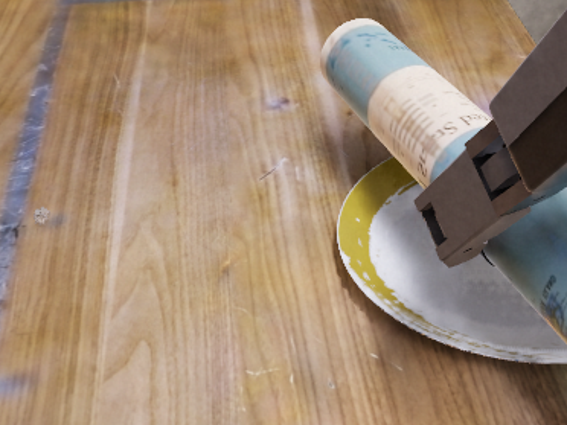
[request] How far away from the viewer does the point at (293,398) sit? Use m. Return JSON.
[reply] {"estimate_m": 0.521}
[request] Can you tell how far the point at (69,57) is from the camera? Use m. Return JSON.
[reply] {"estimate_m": 0.905}
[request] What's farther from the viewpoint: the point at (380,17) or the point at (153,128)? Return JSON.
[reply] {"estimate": "point at (380,17)"}
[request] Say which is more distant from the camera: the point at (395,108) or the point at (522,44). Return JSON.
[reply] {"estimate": "point at (522,44)"}
